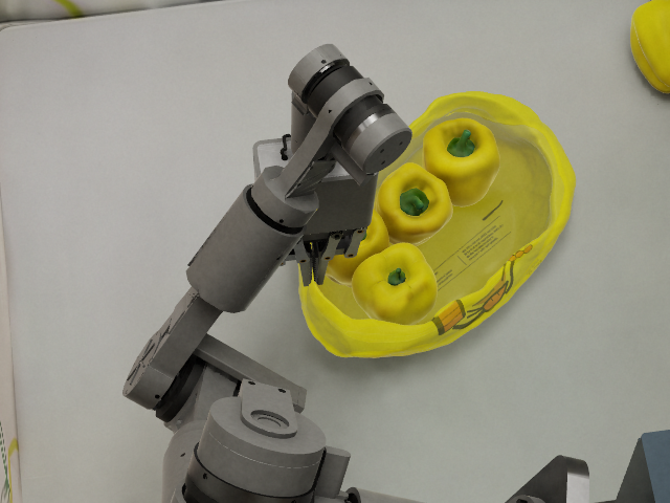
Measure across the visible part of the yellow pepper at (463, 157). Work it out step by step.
Actual span ≈ 7.9 cm
Edges: (437, 124), (488, 189)
Span in the image = √((488 − 437)² + (189 − 124)²) = 83 px
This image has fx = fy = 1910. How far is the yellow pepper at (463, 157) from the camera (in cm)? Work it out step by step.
Depth = focal length × actual span ÷ span in the image = 1910 × 7.9 ÷ 83 = 181.8 cm
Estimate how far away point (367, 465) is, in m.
1.731
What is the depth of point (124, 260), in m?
1.825
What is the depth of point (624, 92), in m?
1.899
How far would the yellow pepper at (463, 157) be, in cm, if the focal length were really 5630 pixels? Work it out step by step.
Depth = focal length × actual span ÷ span in the image = 5630 × 7.9 ÷ 83 = 535.9 cm
